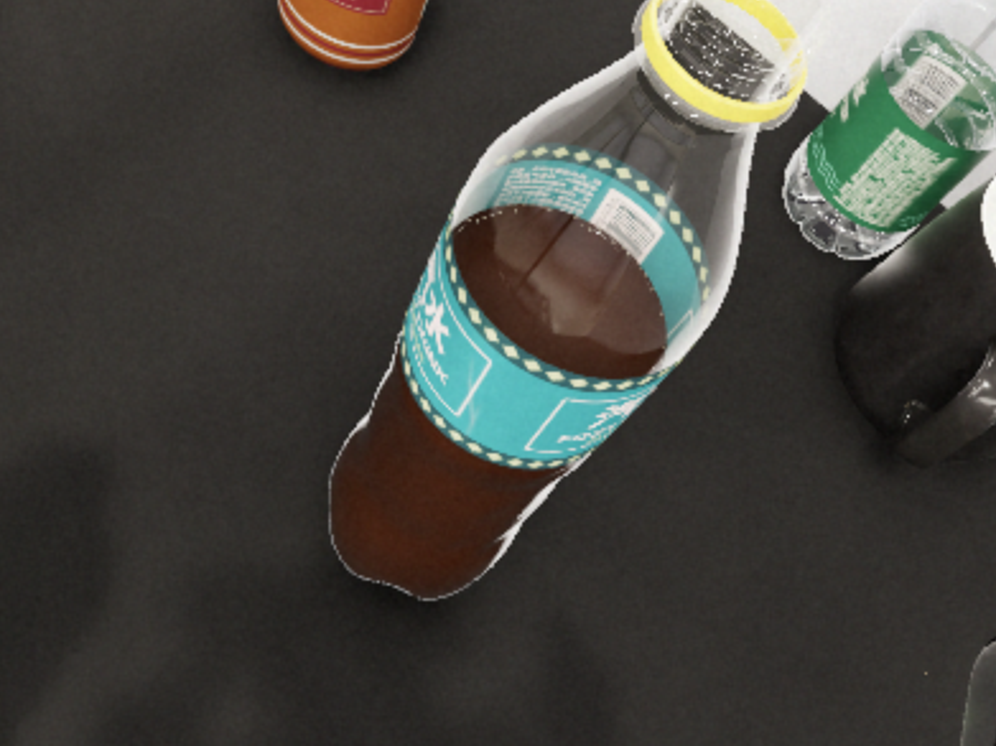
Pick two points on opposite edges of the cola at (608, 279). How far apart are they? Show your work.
Real size ≈ 5.9 cm
Edges: (456, 203), (705, 328)
Size in the image = √((705 − 456)² + (328 − 203)²) = 279 px
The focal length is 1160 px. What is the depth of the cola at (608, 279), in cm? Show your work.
Distance = focal length × real size ÷ size in the image = 1160 × 5.9 ÷ 279 = 24.5 cm
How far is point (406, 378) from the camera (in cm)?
28.8
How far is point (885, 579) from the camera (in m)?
0.453
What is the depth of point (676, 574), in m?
0.425
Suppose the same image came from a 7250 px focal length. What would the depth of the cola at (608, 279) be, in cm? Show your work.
Distance = focal length × real size ÷ size in the image = 7250 × 5.9 ÷ 279 = 153.3 cm
